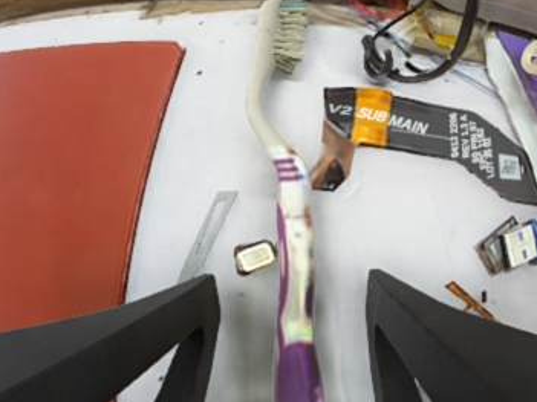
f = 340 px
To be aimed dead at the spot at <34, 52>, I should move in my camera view up.
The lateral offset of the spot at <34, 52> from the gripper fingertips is 13.6cm to the left.
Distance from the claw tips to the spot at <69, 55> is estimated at 14.1cm.
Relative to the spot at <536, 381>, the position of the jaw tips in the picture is higher.
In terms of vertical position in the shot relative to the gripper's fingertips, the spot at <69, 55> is further up.
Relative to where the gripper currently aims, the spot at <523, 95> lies 8.9cm to the right and 5.0cm up.
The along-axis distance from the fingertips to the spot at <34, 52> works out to 6.4cm.
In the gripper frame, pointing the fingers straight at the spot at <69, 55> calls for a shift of 10.7cm to the left and 6.9cm up.
